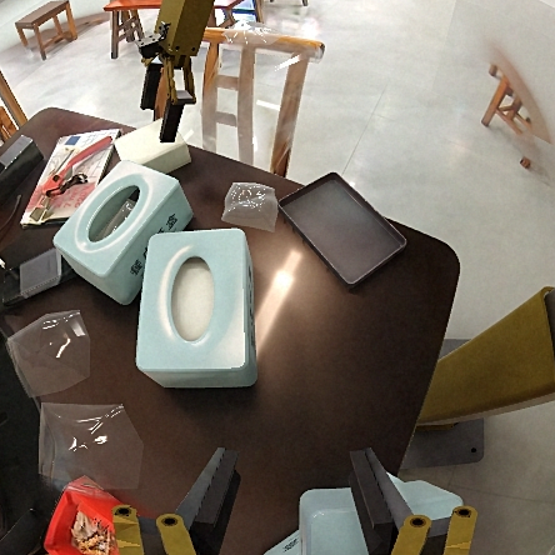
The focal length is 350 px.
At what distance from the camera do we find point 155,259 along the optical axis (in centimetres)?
35.1

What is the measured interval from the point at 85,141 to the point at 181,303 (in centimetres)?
42.5

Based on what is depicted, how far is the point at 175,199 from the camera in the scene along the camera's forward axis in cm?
40.5

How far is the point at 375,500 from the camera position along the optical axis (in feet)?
0.40

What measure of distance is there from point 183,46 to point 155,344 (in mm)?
351

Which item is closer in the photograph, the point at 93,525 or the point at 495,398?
the point at 93,525

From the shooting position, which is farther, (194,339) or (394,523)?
(194,339)

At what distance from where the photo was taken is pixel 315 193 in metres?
0.48

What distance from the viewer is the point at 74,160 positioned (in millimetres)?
499

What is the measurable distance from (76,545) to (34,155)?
629 millimetres

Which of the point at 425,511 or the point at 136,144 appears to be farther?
the point at 136,144

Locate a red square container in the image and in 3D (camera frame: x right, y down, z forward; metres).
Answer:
(55, 548), at (-0.245, 0.305, 0.247)

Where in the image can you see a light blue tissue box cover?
[170, 366]

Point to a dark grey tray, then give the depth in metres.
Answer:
(328,214), 0.464 metres

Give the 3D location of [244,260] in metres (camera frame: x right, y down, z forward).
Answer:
(-0.033, -0.017, 0.349)

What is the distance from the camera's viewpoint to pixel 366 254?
43.5 cm

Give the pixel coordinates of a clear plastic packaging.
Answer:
(89, 458)

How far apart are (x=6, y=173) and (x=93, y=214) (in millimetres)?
298

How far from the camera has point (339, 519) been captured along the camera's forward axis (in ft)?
0.60

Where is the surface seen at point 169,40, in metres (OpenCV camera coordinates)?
(-0.141, -0.291, 0.349)

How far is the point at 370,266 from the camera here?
426 millimetres
